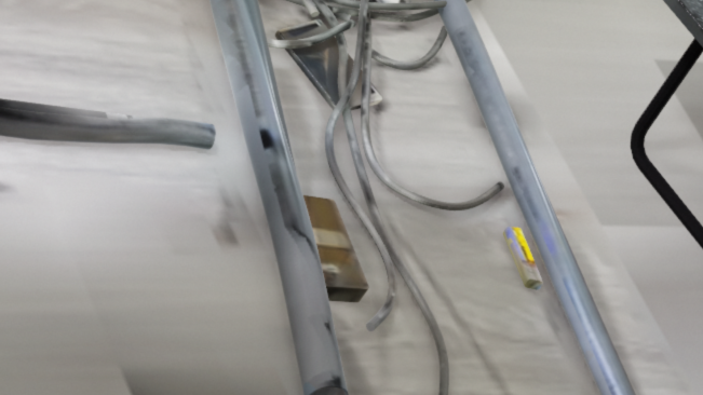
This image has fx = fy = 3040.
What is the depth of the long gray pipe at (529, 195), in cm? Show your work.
Real size ≈ 3.4 cm
Endpoints: (516, 201), (545, 189)
Size in the image = sqrt((545 - 516)^2 + (201 - 189)^2) = 31 px
Depth = focal length * real size / size in the image = 3040 * 3.4 / 31 = 333.4 cm
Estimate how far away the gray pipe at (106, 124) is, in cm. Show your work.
Real size ≈ 3.2 cm
Endpoints: (104, 143), (108, 112)
Size in the image = sqrt((108 - 104)^2 + (143 - 112)^2) = 31 px
Depth = focal length * real size / size in the image = 3040 * 3.2 / 31 = 313.8 cm
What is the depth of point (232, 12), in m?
3.216
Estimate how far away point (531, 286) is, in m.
3.167
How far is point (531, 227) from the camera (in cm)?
321.5
